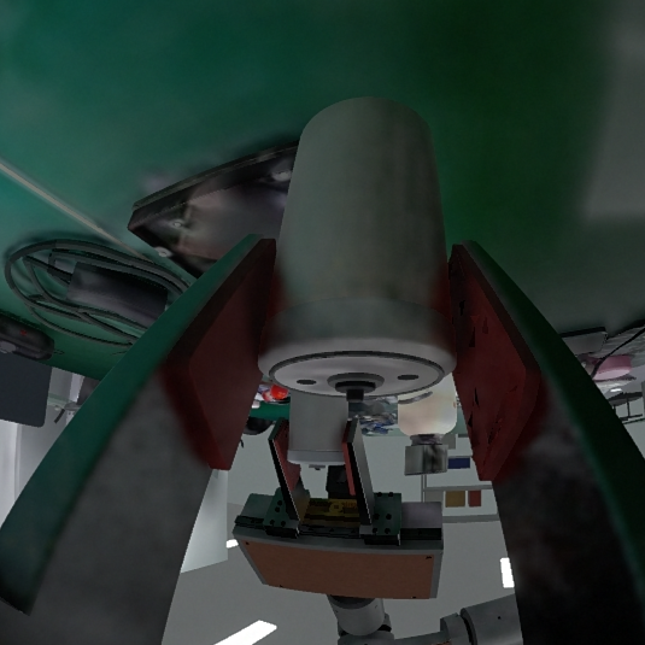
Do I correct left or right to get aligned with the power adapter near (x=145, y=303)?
I'd say left.

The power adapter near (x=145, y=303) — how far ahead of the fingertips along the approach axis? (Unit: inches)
The power adapter near (x=145, y=303): 5.2 inches.

